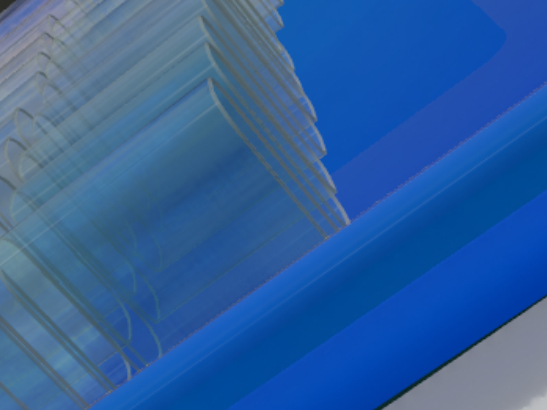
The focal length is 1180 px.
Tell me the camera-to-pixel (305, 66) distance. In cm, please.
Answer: Along the camera's viewing axis, pixel (305, 66) is 28.3 cm out.
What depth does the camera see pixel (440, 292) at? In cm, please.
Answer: The camera sees pixel (440, 292) at a depth of 15.3 cm.
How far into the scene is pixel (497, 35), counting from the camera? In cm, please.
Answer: The camera is separated from pixel (497, 35) by 22.8 cm.
